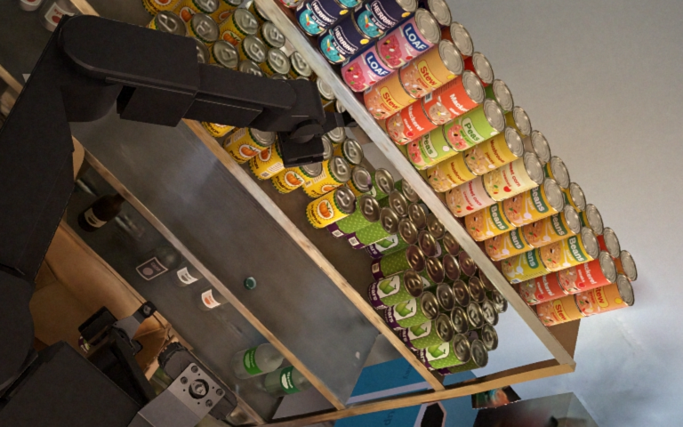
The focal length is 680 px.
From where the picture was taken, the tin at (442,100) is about 96.7 centimetres away.
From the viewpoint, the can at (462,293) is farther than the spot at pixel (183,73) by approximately 54.8 centimetres.
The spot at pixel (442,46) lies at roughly 93.9 centimetres from the camera.
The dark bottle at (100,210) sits 152.8 centimetres from the camera.
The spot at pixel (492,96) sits 99.9 centimetres from the camera.
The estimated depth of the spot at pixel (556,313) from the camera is 114.2 centimetres.
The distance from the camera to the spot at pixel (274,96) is 93.8 centimetres.
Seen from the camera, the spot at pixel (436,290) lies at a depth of 133.1 centimetres.
